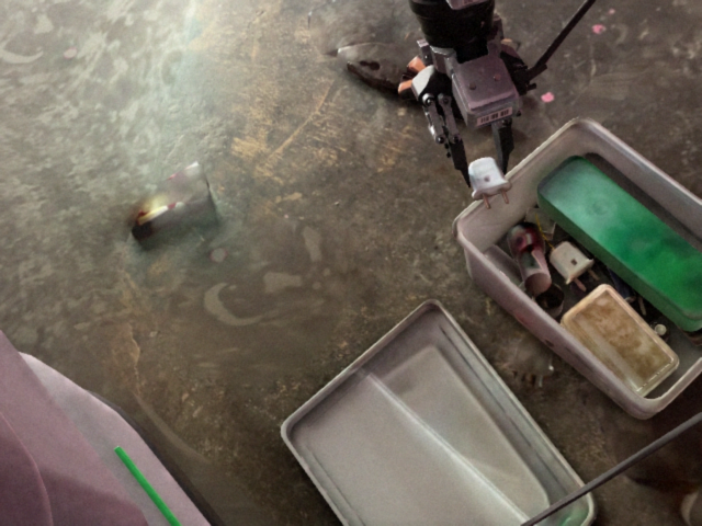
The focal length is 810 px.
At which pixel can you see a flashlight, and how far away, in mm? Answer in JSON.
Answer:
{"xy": [527, 253], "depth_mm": 795}

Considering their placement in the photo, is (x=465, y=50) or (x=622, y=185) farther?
(x=622, y=185)

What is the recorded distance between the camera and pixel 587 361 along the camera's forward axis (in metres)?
0.692

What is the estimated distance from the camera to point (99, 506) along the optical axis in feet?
0.957

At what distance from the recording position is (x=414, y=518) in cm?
74.5

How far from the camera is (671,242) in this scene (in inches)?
29.95

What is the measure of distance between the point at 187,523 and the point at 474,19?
0.431 metres

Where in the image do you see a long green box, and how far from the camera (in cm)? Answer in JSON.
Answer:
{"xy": [664, 256], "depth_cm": 75.7}

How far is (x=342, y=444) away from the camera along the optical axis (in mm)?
788

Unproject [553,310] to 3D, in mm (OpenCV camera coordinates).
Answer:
(196, 46, 789)

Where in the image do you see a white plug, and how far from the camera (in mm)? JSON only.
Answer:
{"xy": [487, 186], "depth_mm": 740}

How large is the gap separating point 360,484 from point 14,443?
24.51 inches

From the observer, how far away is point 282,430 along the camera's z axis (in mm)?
791

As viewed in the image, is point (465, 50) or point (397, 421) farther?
point (397, 421)

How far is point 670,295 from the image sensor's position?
2.433 ft

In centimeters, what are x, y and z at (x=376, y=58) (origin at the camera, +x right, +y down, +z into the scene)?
(3.1, -24.6, 97.8)

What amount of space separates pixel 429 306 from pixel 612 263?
0.600 feet

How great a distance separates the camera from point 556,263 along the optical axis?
0.800m

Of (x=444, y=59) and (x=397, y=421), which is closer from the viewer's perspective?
(x=444, y=59)

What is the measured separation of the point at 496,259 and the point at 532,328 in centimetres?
8.0
